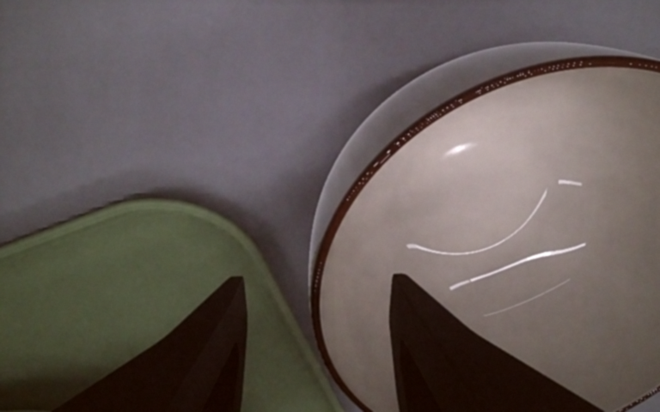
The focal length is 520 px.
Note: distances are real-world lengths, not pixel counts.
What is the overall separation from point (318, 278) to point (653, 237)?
111 millimetres

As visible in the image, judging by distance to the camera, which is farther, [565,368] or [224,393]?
[565,368]

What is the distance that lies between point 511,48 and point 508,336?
106 mm

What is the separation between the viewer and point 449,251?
0.600 ft

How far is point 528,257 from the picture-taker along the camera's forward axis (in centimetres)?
18.4

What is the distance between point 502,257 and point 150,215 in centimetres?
12.2

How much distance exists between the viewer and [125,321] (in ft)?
0.63

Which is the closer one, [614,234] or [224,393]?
[224,393]

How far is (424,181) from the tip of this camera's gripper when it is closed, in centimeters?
6.7

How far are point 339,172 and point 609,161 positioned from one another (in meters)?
0.09

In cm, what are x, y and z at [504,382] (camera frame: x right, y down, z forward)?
(2.2, 2.3, 6.6)

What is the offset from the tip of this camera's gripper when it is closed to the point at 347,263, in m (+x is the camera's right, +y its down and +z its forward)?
(0.008, -0.003, 0.044)

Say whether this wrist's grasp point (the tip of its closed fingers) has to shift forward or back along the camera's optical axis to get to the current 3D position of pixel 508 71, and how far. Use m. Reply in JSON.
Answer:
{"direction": "back", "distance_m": 0.018}

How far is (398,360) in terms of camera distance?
0.354ft

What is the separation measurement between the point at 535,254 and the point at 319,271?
3.95 inches

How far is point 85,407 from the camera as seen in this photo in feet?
0.20

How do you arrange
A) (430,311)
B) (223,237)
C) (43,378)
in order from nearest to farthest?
1. (430,311)
2. (223,237)
3. (43,378)

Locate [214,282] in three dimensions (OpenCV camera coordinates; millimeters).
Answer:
(-42, 28, 187)

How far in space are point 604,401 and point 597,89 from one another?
0.09 m

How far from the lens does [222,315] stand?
9.0cm

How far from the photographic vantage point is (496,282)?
0.610 feet

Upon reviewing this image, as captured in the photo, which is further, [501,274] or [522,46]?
[501,274]

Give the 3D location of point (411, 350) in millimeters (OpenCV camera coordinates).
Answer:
(15, 27, 95)

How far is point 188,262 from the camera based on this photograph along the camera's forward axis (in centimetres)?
18.1

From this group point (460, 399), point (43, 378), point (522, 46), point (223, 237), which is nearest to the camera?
point (460, 399)

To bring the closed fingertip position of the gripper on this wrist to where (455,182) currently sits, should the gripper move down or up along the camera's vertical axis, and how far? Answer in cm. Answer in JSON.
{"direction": "up", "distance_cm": 2.8}

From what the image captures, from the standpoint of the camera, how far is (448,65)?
120mm
